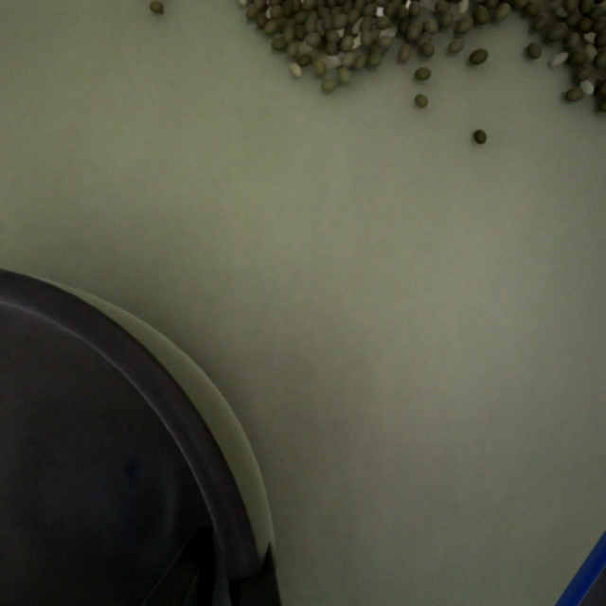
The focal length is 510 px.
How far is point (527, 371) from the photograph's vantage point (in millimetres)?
150

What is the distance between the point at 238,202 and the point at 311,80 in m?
0.046

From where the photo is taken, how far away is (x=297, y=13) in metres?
0.160

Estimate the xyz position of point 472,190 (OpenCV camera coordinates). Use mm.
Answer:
(51, -34, 153)

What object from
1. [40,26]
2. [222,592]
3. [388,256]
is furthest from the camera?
[40,26]

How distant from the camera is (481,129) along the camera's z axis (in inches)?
5.98

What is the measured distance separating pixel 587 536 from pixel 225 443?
11.5 centimetres

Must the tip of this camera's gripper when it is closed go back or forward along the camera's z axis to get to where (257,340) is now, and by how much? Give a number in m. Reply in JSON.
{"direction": "forward", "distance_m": 0.054}

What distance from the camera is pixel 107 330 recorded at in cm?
9.9

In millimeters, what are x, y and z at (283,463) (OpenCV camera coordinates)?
(-6, 53, 168)

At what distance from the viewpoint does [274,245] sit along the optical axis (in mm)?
168

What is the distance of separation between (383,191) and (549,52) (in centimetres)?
6.1

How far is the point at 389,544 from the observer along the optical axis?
160mm

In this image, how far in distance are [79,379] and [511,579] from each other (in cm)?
14.5

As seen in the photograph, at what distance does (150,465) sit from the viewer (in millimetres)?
159

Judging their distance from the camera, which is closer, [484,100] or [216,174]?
[484,100]

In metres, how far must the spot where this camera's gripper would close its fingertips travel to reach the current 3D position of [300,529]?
0.058

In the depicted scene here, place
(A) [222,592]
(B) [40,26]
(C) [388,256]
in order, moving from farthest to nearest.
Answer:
(B) [40,26]
(C) [388,256]
(A) [222,592]

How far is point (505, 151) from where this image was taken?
0.493 feet

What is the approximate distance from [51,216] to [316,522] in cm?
14.5

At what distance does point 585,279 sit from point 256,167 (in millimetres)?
107

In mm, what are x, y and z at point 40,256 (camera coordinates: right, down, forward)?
(-98, -18, 189)

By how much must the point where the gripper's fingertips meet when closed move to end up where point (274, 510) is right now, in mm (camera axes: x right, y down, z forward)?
(6, 14, 54)

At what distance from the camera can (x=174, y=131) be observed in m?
0.175

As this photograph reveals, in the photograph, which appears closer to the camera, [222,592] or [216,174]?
[222,592]

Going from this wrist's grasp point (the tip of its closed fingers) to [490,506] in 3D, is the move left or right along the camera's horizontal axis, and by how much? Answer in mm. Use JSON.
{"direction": "right", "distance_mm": 72}

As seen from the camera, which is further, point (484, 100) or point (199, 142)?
point (199, 142)
